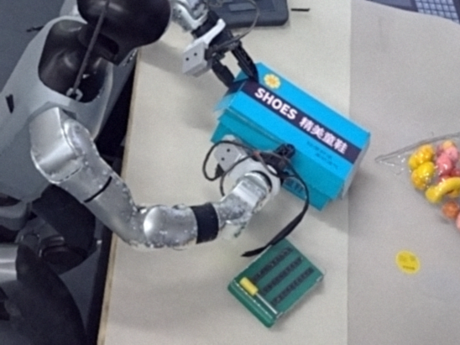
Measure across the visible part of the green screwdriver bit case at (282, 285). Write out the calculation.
Real span ≈ 10.0 cm
Endpoints: (256, 257), (298, 302)
Span in the image = √((298 − 256)² + (302 − 257)²) = 62 px
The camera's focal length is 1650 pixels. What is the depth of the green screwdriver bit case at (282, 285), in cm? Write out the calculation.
Depth = focal length × real span / span in the image = 1650 × 10.0 / 62 = 266.1 cm
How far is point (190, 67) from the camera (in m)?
2.793
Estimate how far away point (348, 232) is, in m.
2.860
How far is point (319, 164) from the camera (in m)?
2.794
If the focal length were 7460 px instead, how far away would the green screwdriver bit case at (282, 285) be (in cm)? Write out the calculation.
Depth = focal length × real span / span in the image = 7460 × 10.0 / 62 = 1203.2 cm
